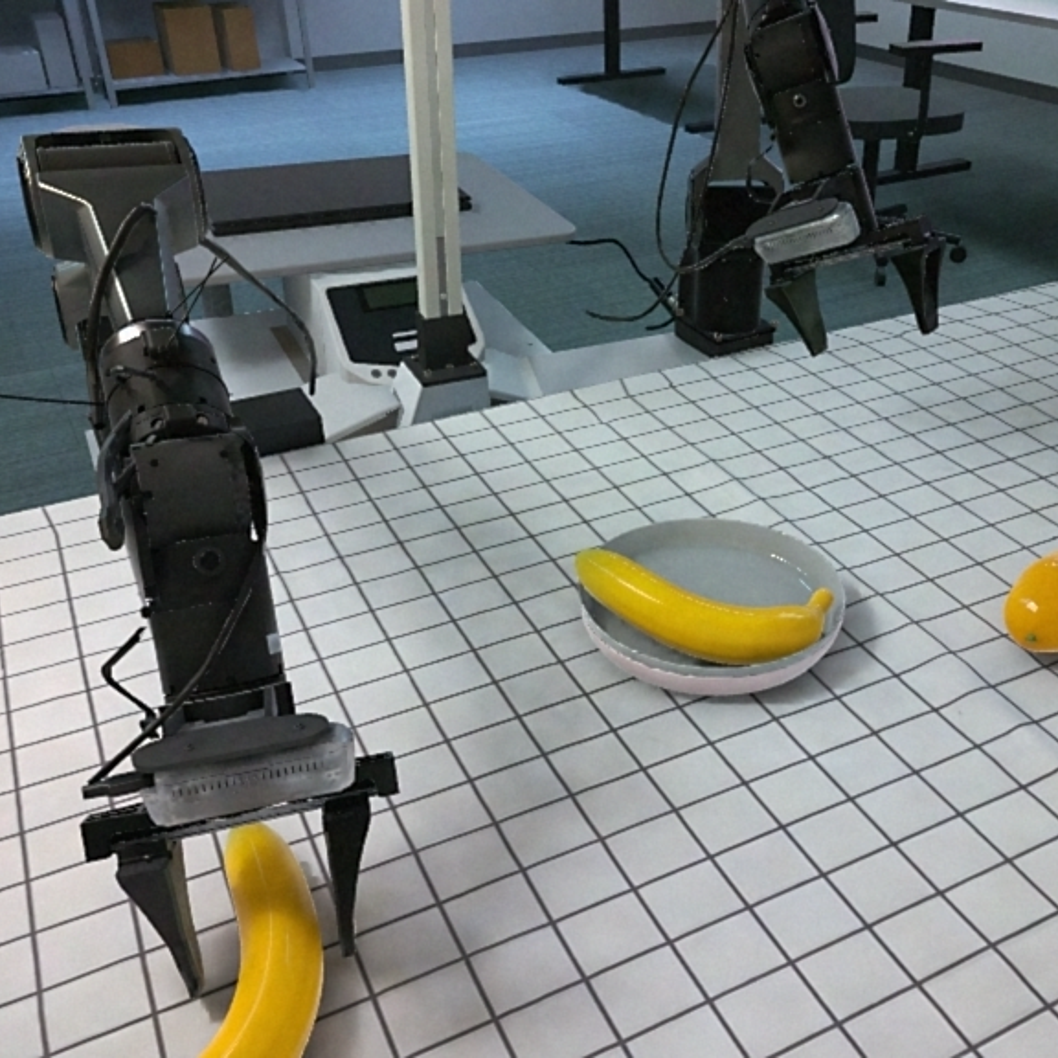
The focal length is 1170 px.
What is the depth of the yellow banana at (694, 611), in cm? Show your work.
Physical size ≈ 15.7 cm
Opposite edges: (589, 593), (820, 634)
Apparent size = sqrt((820 - 589)^2 + (634 - 593)^2) = 235 px
Distance = focal length * physical size / apparent size = 1170 * 15.7 / 235 = 78.2 cm
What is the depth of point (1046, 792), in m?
0.687
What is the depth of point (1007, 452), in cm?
105.4
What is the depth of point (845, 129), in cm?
91.7
